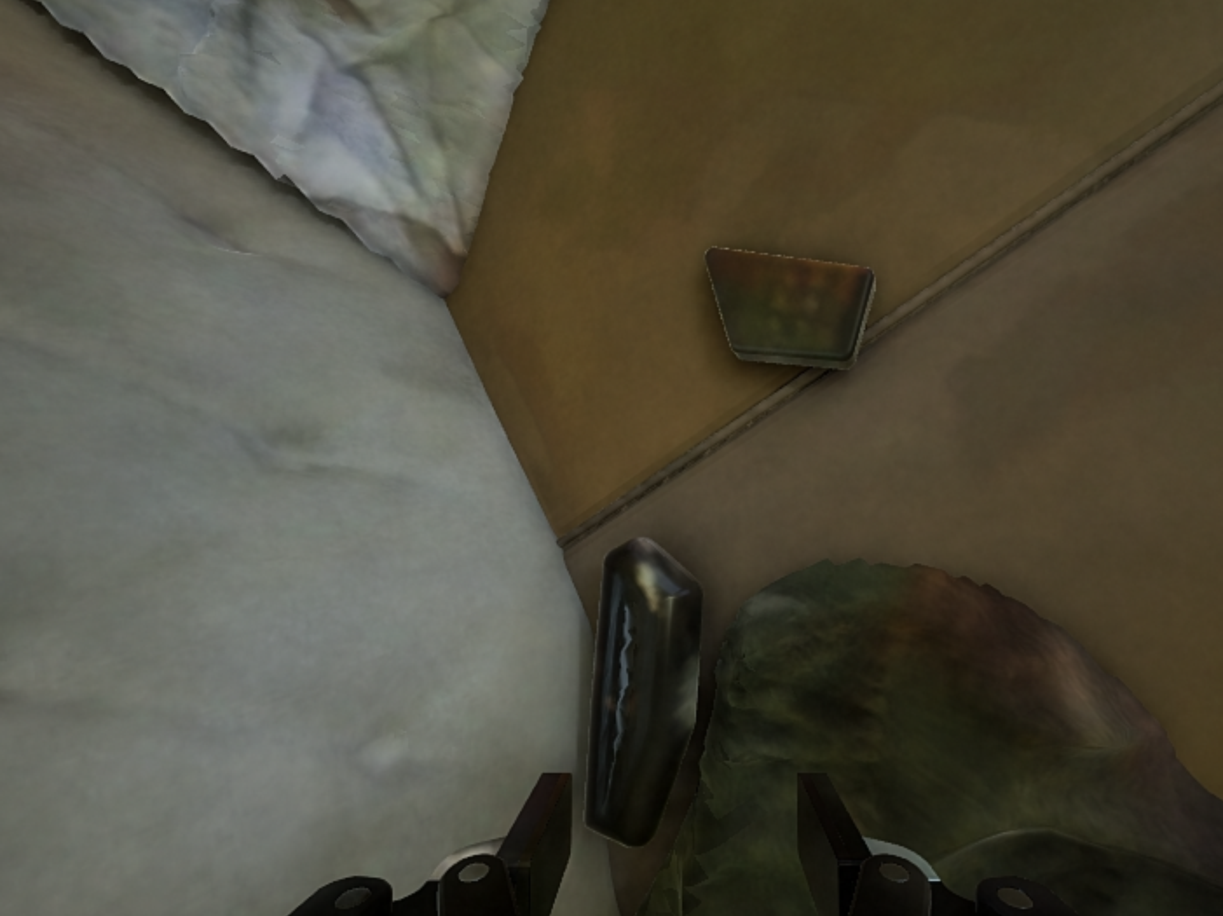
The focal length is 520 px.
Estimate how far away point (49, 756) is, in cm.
16.8
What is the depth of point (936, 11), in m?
0.26
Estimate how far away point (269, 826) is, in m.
0.19
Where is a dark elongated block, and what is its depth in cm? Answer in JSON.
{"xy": [634, 616], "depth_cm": 24.4}
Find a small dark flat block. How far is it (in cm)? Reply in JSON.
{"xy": [787, 293], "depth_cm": 26.1}
